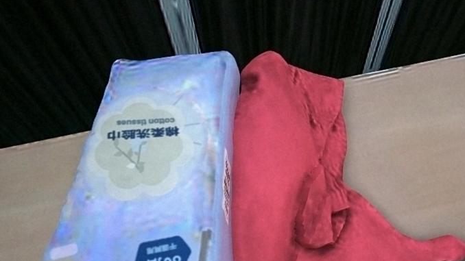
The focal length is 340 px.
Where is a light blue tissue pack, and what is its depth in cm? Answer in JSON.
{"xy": [147, 133], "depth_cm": 25.4}
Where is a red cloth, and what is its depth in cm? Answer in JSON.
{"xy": [293, 174], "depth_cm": 26.7}
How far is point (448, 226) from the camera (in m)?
0.292
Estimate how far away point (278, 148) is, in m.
0.269
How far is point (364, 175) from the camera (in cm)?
32.2
